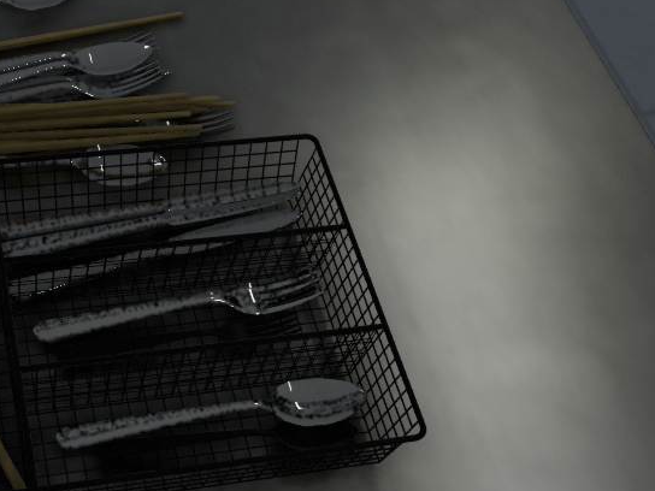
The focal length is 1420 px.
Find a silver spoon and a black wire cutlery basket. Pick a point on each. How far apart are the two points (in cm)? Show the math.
Silver spoon: at (331, 395), depth: about 89.2 cm
Black wire cutlery basket: at (17, 388), depth: about 81.8 cm
Difference across the image: about 18.5 cm
Depth difference = 89.2 - 81.8 = 7.4 cm
Total distance = sqrt(difference across the image^2 + depth difference^2) = sqrt(18.5^2 + 7.4^2) = 19.9 cm
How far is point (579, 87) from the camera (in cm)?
114.6
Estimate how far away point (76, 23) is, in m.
1.131
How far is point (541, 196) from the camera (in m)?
1.052
